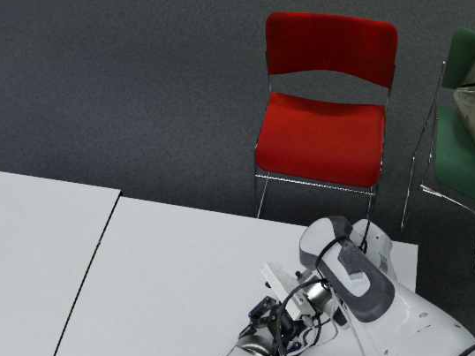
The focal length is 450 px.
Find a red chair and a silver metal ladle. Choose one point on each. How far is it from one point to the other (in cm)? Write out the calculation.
Red chair: at (343, 137), depth ≈ 155.3 cm
Silver metal ladle: at (256, 348), depth ≈ 82.4 cm
Offset in the image plane ≈ 63.3 cm
Depth offset = 155.3 - 82.4 = 72.9 cm
Total distance = sqrt(offset in the image plane^2 + depth offset^2) = sqrt(63.3^2 + 72.9^2) = 96.5 cm
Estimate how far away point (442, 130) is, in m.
1.50
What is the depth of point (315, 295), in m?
0.78
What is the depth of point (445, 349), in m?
0.42
